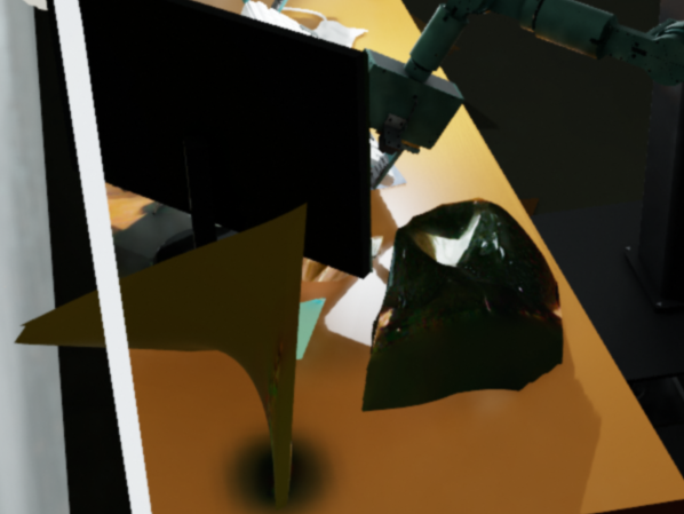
the black plastic rubbish bag at 486,293 depth: 2.11 m.
the black plastic rubbish bag at 486,293 ↔ the spot at pixel 246,1 distance: 0.74 m.
the spot at pixel 79,461 vs the spot at pixel 129,21 farther: The spot at pixel 79,461.
the spot at pixel 144,134 camera range: 2.25 m.
